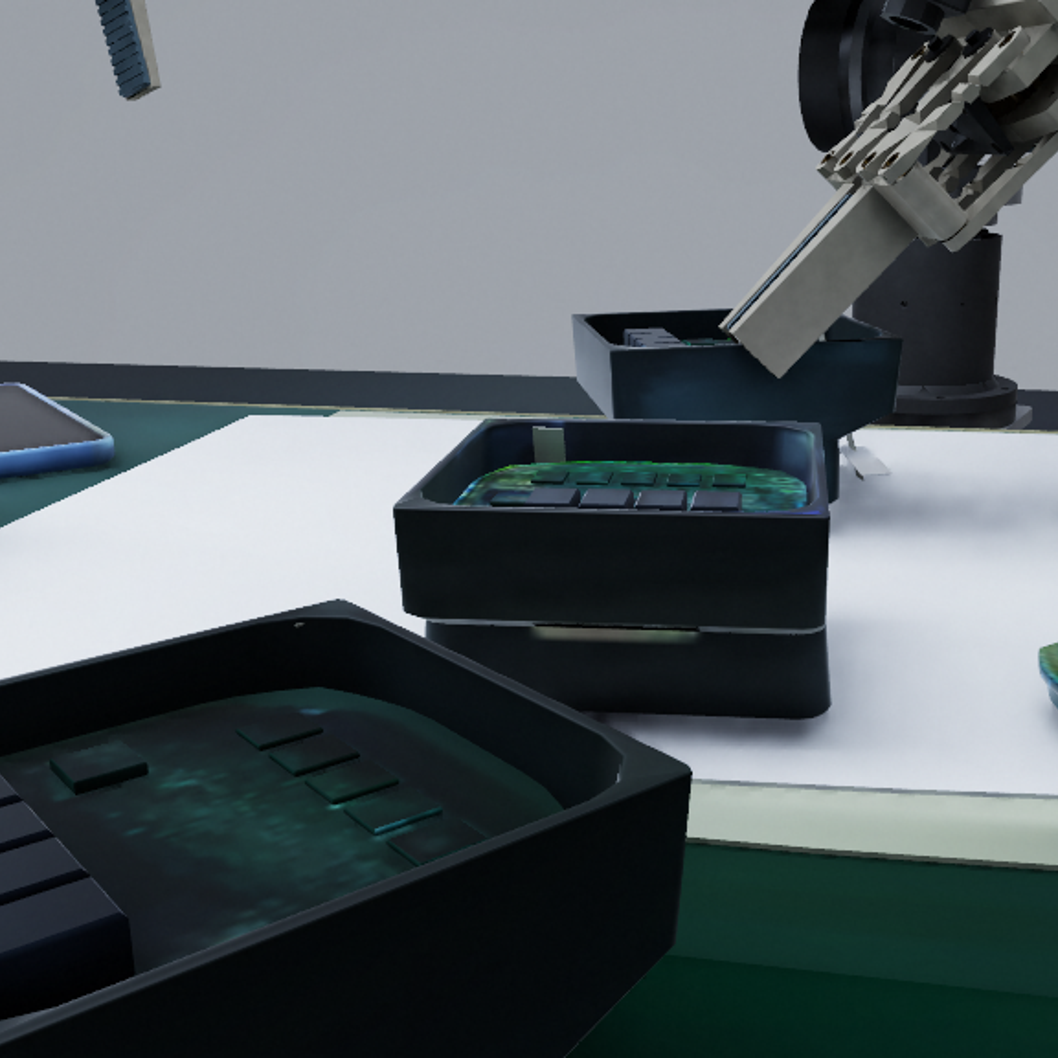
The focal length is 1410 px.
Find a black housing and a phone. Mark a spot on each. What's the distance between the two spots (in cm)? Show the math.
Black housing: at (748, 641), depth ≈ 30.0 cm
Phone: at (56, 434), depth ≈ 56.7 cm
Difference across the image ≈ 26.4 cm
Depth difference = 56.7 - 30.0 = 26.7 cm
Total distance = sqrt(difference across the image^2 + depth difference^2) = sqrt(26.4^2 + 26.7^2) = 37.5 cm
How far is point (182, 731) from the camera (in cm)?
20.8
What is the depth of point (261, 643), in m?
0.22
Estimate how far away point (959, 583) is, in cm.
39.7
